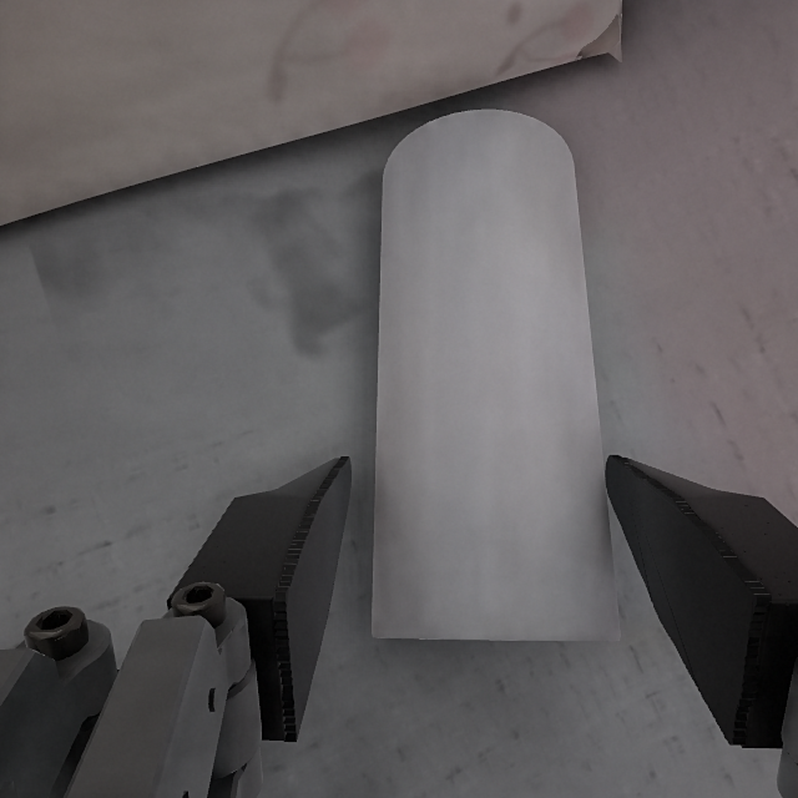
With 6 centimetres more along my pointing direction, would I still be short of point 347,52?
Answer: No.
Measure how far point 349,16 sits above or below the gripper's centerline in the wrist view. In centimeters, please. A rough figure will do. Write numbers in words.
Answer: Nine centimetres up.
Does point 347,52 sit on the left-hand side of the gripper in this picture?
Answer: Yes.
